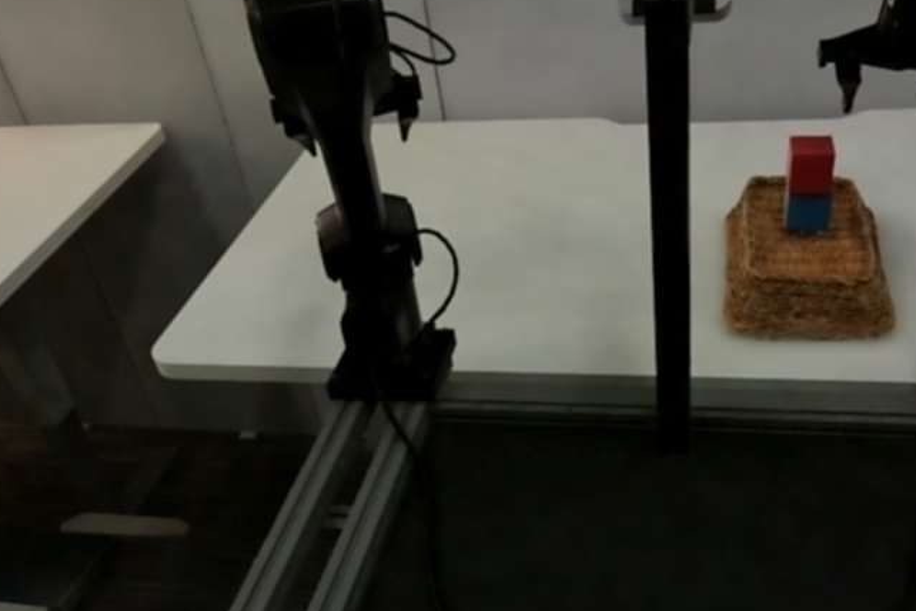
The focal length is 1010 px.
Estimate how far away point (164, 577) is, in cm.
200.9
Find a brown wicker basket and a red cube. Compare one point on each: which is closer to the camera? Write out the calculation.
Brown wicker basket: at (849, 203), depth: about 125.9 cm
Red cube: at (809, 173), depth: about 114.3 cm
Depths: 114.3 < 125.9
Answer: red cube
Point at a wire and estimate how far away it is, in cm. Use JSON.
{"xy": [410, 448], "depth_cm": 98.2}
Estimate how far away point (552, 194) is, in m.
1.483
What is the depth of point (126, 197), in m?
1.966
